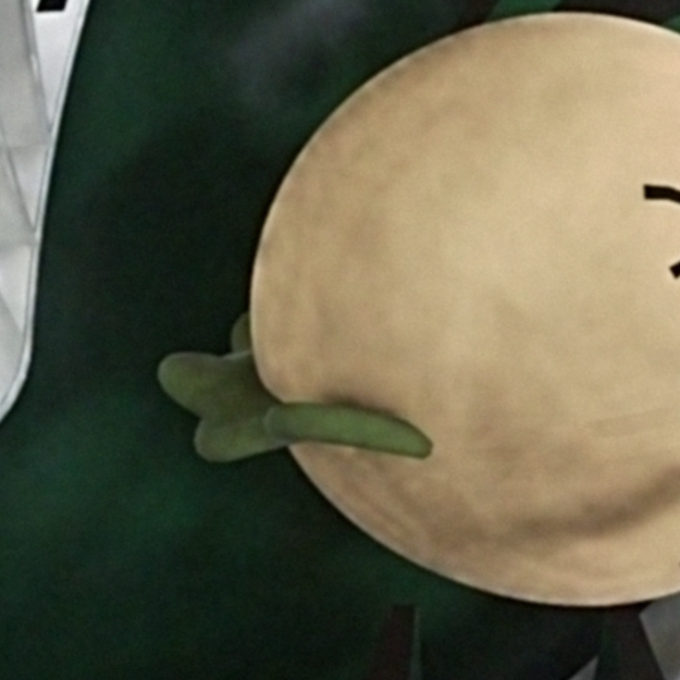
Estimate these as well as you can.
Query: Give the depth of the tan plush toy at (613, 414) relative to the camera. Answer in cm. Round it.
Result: roughly 5 centimeters
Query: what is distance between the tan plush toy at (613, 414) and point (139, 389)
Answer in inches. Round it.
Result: roughly 4 inches
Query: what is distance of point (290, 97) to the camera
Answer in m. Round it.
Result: roughly 0.16 meters
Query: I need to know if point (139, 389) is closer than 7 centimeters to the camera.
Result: nope
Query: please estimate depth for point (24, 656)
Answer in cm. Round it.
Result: roughly 10 centimeters
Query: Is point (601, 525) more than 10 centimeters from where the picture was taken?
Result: nope
